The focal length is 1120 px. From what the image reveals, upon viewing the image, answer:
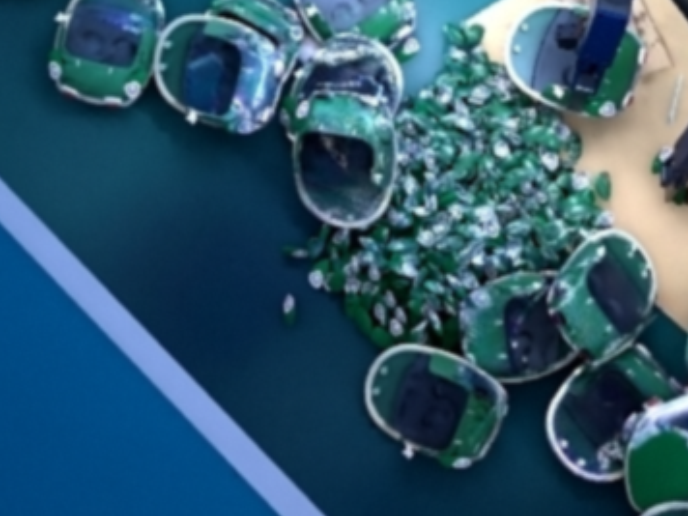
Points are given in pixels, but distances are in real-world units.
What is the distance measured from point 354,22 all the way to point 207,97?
226 mm

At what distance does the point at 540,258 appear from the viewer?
4.762ft

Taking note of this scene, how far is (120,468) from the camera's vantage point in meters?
1.514

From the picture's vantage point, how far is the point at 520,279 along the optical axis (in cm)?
144.0

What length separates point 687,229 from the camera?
1.500 metres

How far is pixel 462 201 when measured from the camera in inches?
57.94

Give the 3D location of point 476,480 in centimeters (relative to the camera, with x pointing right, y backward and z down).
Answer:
(17.4, -149.2, 28.9)

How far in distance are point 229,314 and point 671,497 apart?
2.021 feet

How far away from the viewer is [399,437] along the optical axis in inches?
58.67

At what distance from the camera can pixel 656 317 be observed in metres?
1.496

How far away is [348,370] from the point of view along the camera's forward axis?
4.953 ft

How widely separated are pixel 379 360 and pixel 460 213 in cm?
21.7

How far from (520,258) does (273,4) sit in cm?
48.2

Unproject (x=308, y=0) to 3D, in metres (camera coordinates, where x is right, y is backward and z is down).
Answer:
(-0.049, -1.520, -0.353)
